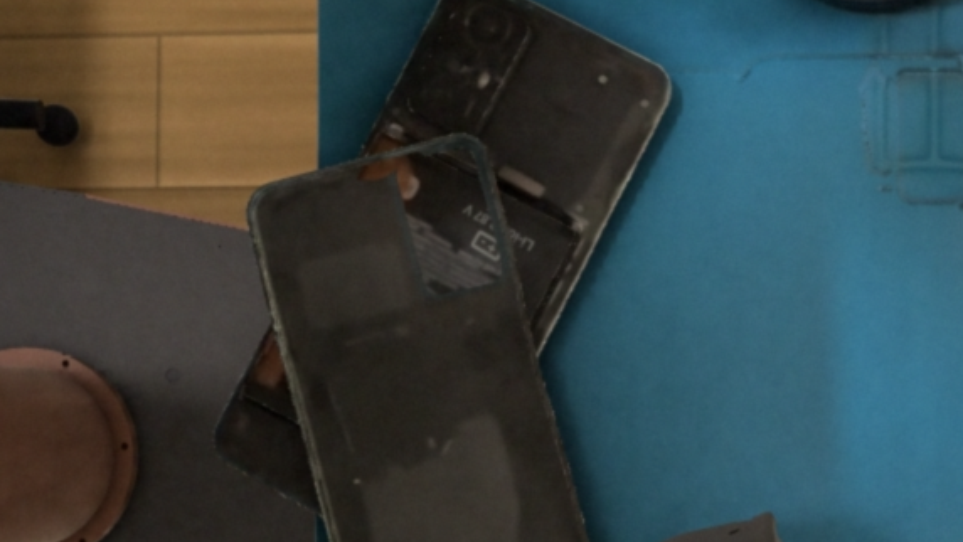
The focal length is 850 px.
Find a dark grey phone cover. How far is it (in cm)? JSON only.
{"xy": [372, 374], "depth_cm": 24.8}
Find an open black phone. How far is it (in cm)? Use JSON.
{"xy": [561, 128], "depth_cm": 25.0}
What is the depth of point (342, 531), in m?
0.247
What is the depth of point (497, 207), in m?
0.246
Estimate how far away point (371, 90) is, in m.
0.263
